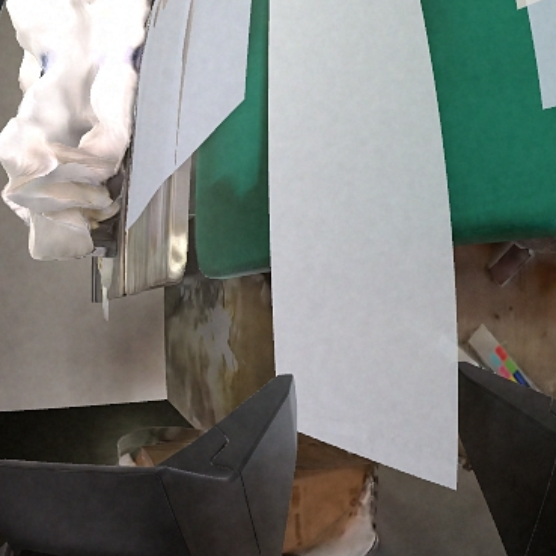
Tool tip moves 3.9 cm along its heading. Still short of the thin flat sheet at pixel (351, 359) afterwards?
No
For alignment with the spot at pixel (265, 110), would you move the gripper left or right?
Left
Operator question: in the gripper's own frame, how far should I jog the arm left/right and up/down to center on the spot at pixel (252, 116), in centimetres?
Left 5 cm, up 8 cm
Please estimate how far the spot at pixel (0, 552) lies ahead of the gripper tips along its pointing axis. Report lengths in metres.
0.02 m
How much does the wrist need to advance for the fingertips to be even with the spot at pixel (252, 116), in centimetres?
12 cm
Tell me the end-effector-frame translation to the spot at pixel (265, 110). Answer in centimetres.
Left 4 cm, up 8 cm, forward 11 cm
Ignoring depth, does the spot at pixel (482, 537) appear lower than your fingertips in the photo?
Yes
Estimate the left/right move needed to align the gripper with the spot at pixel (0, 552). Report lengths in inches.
Left 8 in
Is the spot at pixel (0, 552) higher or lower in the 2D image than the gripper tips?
Lower
